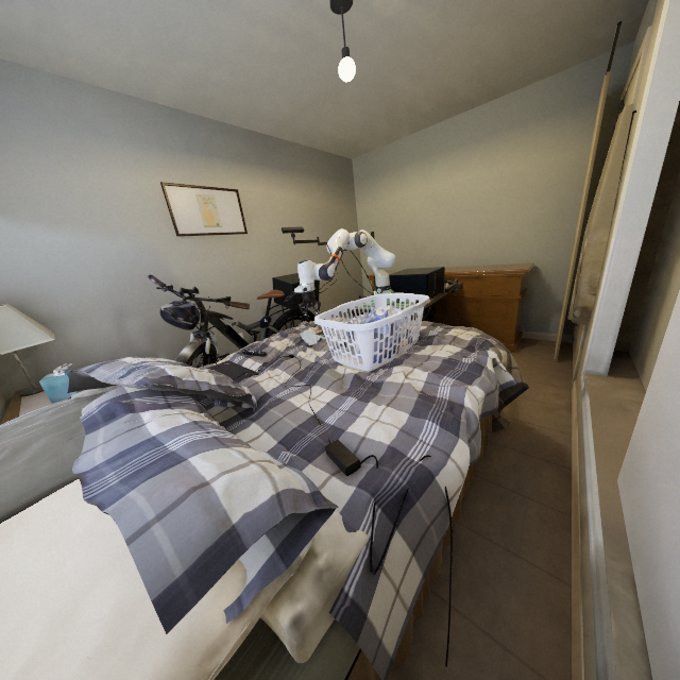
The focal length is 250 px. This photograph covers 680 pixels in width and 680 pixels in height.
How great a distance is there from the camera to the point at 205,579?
31.6cm

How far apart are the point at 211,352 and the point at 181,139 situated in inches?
69.73

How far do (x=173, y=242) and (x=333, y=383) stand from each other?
1.99m

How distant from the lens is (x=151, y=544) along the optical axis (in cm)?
32.1

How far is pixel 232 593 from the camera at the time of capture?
38.7cm

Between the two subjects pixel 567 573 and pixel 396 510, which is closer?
pixel 396 510

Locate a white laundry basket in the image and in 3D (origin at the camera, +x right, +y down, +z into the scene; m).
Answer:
(368, 352), at (0.125, 0.054, 1.119)

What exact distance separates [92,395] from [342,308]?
1193 millimetres

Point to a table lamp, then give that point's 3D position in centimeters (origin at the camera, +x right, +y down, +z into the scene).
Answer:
(16, 325), at (-176.6, -7.8, 137.2)

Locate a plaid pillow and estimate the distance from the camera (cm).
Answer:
(128, 463), 45.3 cm

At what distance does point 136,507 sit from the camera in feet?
1.16

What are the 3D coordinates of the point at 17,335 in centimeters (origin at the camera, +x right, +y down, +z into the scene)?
(-175.6, -2.6, 136.9)

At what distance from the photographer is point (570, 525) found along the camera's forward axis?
1.08m

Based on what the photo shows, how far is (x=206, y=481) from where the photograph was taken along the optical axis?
40.1cm

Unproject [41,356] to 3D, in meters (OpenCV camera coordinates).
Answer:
(-1.956, 0.108, 1.650)

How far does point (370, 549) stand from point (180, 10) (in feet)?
7.75

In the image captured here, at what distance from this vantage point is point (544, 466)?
135.1 cm

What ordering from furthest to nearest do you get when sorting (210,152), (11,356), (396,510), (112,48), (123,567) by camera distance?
(210,152)
(11,356)
(112,48)
(396,510)
(123,567)

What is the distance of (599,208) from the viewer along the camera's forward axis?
1.47 metres

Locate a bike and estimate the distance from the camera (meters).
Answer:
[286, 284], 2.397 meters

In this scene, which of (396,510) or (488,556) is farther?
(488,556)
